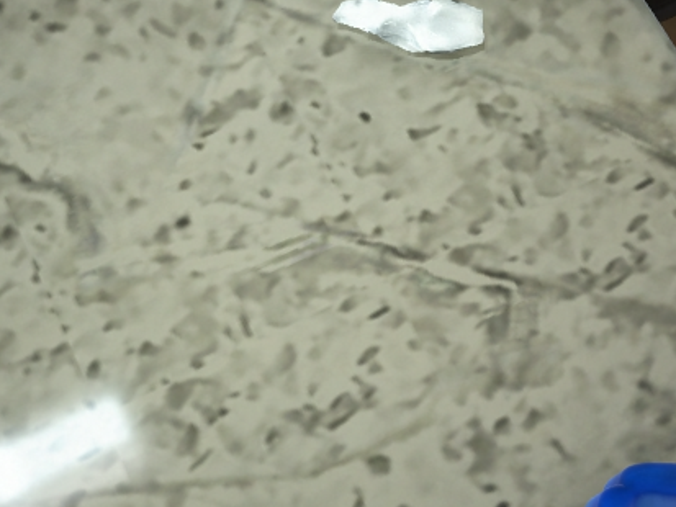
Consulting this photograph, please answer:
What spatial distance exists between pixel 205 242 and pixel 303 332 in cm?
2.2

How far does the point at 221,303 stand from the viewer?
202mm

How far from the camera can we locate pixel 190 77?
214 mm

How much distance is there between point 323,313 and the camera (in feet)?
0.661

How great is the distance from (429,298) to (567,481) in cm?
3.6

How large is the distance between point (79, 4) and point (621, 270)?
0.339 feet

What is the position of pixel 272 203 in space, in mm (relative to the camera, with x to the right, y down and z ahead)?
(-11, -8, 207)

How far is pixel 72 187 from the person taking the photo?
20.7 centimetres

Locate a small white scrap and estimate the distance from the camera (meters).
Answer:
[447,20], 0.216 meters

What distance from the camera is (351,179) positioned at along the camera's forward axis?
0.686ft

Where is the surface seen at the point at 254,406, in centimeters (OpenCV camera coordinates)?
(-1.3, 2.4, 19.6)

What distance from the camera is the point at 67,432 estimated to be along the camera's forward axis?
0.194 metres

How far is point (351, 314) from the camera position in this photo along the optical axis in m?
0.201

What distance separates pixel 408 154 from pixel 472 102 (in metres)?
0.015

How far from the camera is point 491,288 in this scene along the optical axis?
0.667 ft
